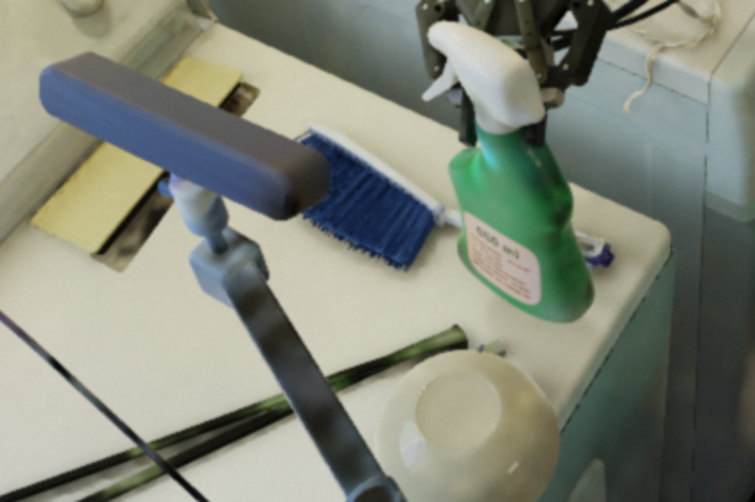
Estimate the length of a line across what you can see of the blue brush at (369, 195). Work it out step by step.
Real size: about 7.5 cm
Edge pixels: (340, 240), (389, 166)
Apparent size = sqrt((389 - 340)^2 + (240 - 166)^2) = 89 px
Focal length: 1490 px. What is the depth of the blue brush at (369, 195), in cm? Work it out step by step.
Distance = focal length * real size / apparent size = 1490 * 7.5 / 89 = 125.6 cm
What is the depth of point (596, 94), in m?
1.356
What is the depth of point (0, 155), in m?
1.260
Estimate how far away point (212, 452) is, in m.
1.141
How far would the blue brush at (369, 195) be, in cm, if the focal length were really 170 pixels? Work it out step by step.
Distance = focal length * real size / apparent size = 170 * 7.5 / 89 = 14.3 cm
